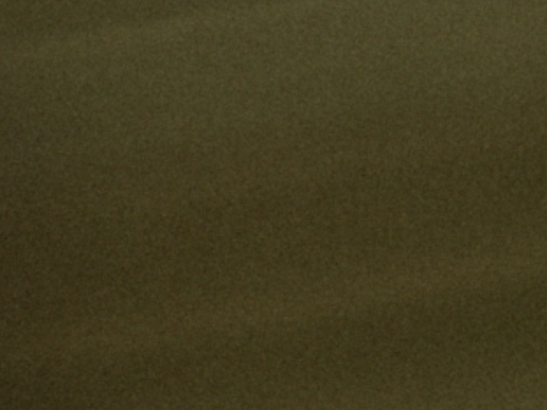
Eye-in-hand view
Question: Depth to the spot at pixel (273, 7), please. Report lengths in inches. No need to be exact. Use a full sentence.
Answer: The spot at pixel (273, 7) is at a depth of 11 inches.

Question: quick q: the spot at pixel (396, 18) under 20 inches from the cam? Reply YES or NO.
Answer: YES.

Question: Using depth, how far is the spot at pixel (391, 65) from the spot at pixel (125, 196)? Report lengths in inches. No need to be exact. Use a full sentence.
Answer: The Euclidean distance from the spot at pixel (391, 65) to the spot at pixel (125, 196) measures 2 inches.

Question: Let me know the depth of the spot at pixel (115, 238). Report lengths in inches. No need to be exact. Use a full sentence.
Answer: From the lens, the spot at pixel (115, 238) is about 10 inches away.

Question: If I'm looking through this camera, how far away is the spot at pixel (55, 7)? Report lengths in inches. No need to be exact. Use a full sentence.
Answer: Seen from the camera, the spot at pixel (55, 7) lies at a depth of 11 inches.

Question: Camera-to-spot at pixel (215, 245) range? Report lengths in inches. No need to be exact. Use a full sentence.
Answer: The range from the camera to the spot at pixel (215, 245) is 10 inches.

